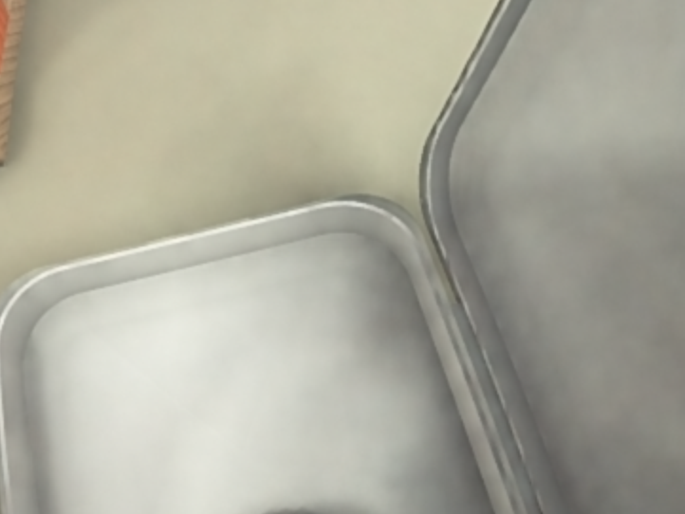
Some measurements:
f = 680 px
How far away from the viewer does pixel 200,452 sit?
[A] 3.1 inches
[B] 5.0 inches
B
What's the camera depth reading for pixel 266,50?
[A] 12.0 inches
[B] 7.6 inches
[C] 19.1 inches
B
So how far away from us is pixel 236,152 in this picture?
[A] 2.1 inches
[B] 6.8 inches
[C] 3.8 inches
B
From where the camera is, is pixel 479,370 the more distant one compared to pixel 65,97?
[A] Yes
[B] No
B
For this image, determine the depth of pixel 268,302.
[A] 5.6 inches
[B] 3.1 inches
A
Report the depth value at pixel 668,217.
[A] 3.4 inches
[B] 6.9 inches
A
Can you measure pixel 65,97 to pixel 479,370?
[A] 12.5 inches
[B] 5.5 inches
[C] 8.3 inches
[D] 18.8 inches
B
